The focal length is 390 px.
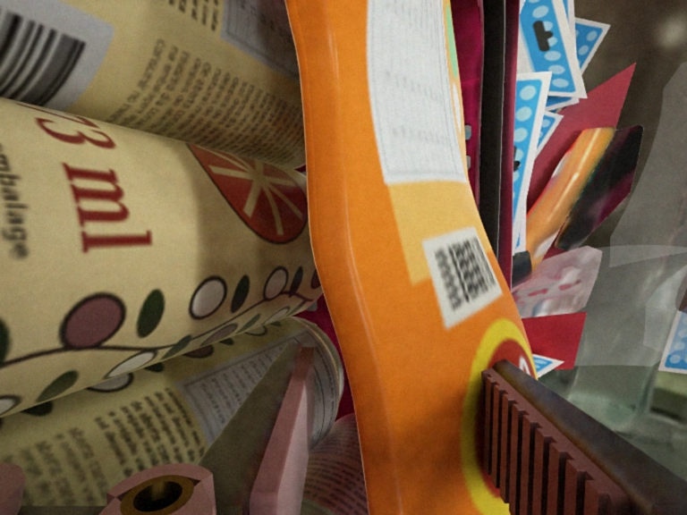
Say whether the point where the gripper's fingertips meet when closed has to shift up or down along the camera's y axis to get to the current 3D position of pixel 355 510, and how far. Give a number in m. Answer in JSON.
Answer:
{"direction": "down", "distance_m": 0.045}

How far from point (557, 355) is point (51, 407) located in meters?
0.26

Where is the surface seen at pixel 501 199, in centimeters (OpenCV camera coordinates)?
(8.4, -3.1, 20.8)

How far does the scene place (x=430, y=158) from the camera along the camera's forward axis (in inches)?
3.72

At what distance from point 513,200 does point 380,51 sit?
0.18 m

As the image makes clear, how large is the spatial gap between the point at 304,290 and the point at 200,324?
4.8cm

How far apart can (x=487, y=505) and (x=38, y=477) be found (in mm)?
88

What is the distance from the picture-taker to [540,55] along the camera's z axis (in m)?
0.25

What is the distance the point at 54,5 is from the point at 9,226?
4.1cm

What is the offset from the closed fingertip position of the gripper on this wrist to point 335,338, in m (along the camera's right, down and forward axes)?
(-0.015, 0.016, 0.133)

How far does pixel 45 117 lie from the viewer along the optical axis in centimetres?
7.5

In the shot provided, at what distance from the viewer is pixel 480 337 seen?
0.276 feet

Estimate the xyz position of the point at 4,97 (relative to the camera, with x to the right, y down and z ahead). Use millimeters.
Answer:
(-67, -32, 77)

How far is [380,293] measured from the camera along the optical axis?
0.233 feet

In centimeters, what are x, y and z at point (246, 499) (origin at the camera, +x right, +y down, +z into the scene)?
(-1.1, 2.7, 4.3)

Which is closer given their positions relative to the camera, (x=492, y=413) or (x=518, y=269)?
(x=492, y=413)

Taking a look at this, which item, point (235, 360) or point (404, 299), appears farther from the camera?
point (235, 360)

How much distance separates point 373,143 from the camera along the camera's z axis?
0.252 ft

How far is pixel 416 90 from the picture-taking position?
93 millimetres

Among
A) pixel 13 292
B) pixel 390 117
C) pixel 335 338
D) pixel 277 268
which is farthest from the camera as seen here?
pixel 335 338

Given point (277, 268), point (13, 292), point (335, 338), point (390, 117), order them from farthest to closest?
point (335, 338)
point (277, 268)
point (390, 117)
point (13, 292)

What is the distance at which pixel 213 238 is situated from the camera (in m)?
0.10

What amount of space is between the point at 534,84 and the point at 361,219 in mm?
215

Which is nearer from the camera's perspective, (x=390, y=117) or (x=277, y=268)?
(x=390, y=117)

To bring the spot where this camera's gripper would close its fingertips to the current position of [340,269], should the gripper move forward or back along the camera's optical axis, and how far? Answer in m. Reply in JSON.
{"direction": "back", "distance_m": 0.032}

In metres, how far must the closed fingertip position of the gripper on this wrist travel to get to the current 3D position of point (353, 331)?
0.04

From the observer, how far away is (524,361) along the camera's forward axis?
94 mm
